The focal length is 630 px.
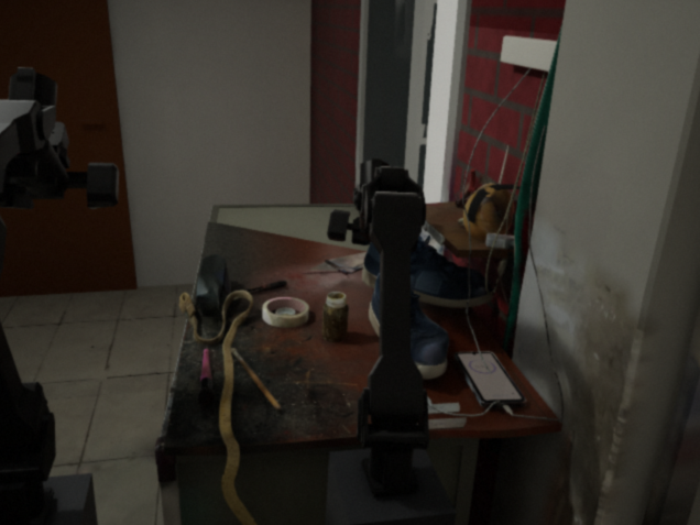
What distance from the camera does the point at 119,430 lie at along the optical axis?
2644 mm

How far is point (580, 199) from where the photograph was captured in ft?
3.092

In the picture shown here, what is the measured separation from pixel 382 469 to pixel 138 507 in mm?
1738

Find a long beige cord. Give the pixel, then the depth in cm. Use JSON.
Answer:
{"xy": [232, 503], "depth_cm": 88.7}

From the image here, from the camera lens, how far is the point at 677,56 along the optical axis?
2.414 ft

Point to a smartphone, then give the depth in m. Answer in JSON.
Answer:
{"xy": [483, 380], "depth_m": 1.089}

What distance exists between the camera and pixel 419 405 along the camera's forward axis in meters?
0.810

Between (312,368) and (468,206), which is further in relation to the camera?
(468,206)

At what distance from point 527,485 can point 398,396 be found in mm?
497

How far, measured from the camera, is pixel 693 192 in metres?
0.763

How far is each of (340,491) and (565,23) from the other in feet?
2.483

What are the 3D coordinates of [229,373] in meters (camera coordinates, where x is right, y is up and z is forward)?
(-0.203, -0.187, 1.064)

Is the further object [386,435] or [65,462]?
[65,462]

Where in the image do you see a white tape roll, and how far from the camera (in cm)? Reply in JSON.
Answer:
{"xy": [291, 318], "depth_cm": 124.0}

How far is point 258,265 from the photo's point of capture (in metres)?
1.531

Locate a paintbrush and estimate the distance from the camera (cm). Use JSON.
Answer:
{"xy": [272, 402], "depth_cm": 99.8}

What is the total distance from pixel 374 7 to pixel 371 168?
50.85 inches

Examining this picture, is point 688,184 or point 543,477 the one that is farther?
point 543,477

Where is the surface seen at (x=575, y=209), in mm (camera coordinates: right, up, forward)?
(341, 80, 958)

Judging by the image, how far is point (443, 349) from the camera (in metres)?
1.080

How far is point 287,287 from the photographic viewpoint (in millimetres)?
1422
